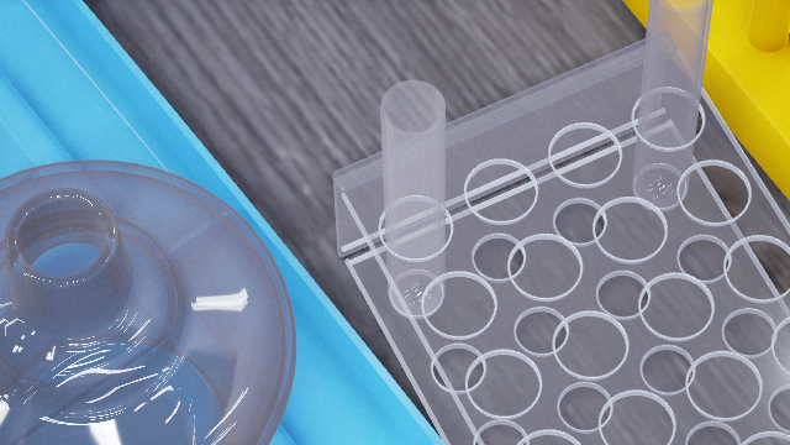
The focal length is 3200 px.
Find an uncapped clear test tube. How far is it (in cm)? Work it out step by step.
Position in the image: (417, 153)
Edges: (382, 169), (445, 169)
Apparent span = 445 - 382 = 63 px
Physical span ≈ 1.2 cm
Distance from the camera = focal length × physical span / apparent span = 3200 × 1.2 / 63 = 61.0 cm
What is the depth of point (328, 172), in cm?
67.0
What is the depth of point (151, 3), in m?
0.691
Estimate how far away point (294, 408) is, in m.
0.642
